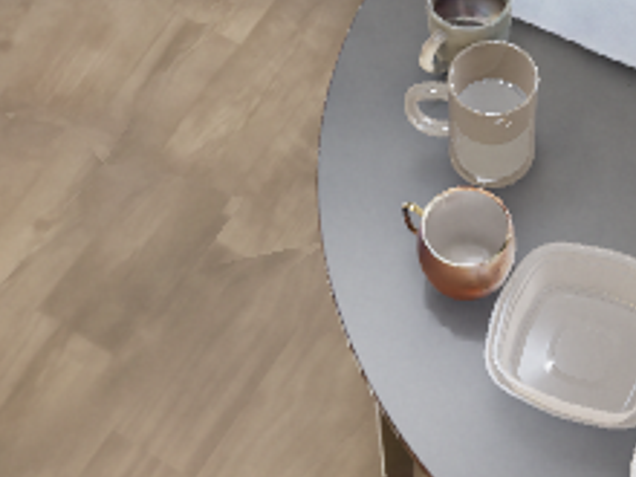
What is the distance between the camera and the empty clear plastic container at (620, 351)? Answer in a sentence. The range from the camera to the empty clear plastic container at (620, 351) is 153 centimeters.
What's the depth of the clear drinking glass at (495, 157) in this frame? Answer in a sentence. The clear drinking glass at (495, 157) is at a depth of 157 centimeters.
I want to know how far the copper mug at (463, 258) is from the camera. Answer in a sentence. From the viewpoint of this photo, the copper mug at (463, 258) is 159 centimeters away.
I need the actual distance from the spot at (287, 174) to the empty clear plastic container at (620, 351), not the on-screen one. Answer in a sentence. The vector from the spot at (287, 174) to the empty clear plastic container at (620, 351) has a length of 107 centimeters.
